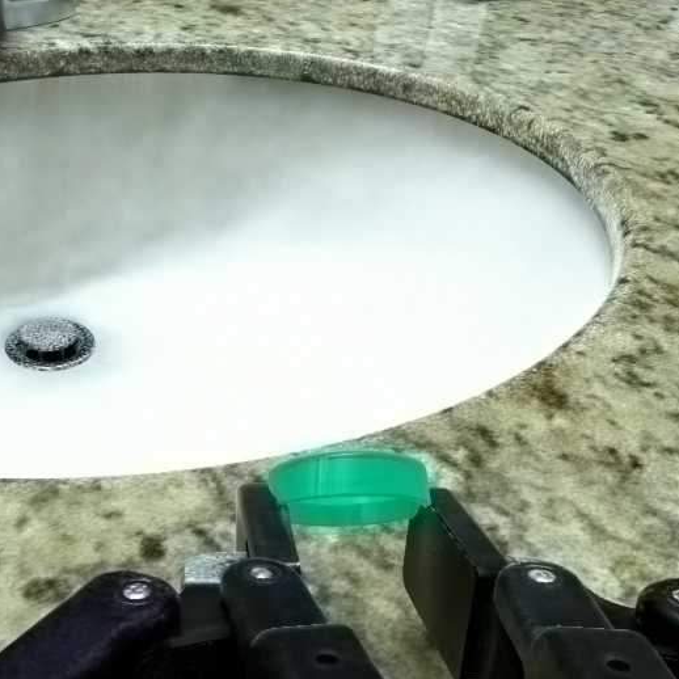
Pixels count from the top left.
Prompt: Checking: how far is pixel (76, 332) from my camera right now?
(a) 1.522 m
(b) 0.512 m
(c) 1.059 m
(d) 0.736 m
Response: b

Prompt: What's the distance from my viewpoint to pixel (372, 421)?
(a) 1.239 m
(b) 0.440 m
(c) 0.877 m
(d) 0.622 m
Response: b

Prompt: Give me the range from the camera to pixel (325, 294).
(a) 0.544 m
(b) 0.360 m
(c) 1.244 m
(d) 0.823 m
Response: a

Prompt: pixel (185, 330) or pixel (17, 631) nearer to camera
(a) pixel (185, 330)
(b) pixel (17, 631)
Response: b

